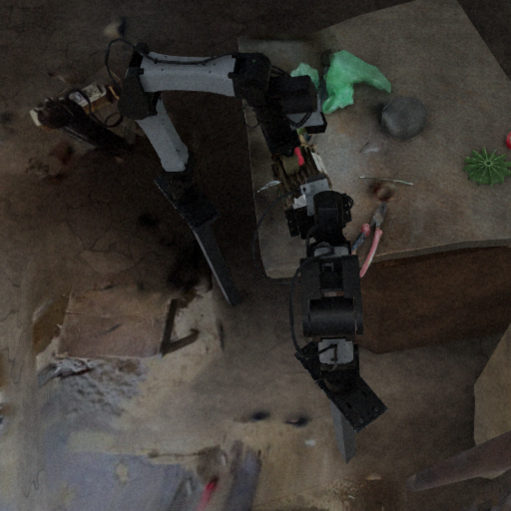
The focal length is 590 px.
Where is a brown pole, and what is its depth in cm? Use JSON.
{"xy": [455, 466], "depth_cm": 120.3}
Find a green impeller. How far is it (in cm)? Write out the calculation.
Pixel: (491, 166)
Edge pixels: (467, 165), (506, 168)
Apparent size = √((506 - 467)² + (168 - 165)²) = 39 px
Real size ≈ 9.6 cm
Distance = focal length × real size / apparent size = 590 × 9.6 / 39 = 145.2 cm
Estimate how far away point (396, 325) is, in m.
1.722
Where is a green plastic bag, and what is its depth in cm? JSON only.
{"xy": [347, 66], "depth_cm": 160.2}
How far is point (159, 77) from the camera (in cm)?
111.5
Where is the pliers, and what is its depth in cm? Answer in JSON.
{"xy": [377, 216], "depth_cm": 140.4}
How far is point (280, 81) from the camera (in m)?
1.133
